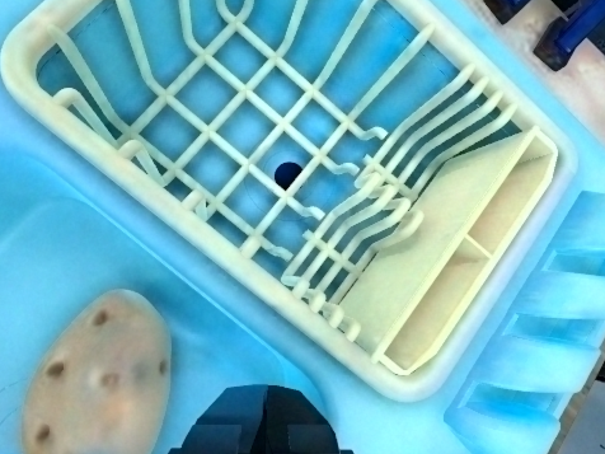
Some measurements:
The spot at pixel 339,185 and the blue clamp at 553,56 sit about 20.5cm from each other.
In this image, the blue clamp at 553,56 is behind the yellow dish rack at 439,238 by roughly 13.5cm.
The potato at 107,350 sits 11.9cm from the camera.
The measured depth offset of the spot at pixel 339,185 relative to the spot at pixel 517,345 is 6.0cm.
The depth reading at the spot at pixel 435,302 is 13.7cm.
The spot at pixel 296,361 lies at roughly 11.7cm from the camera.
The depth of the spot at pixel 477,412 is 12.1cm.
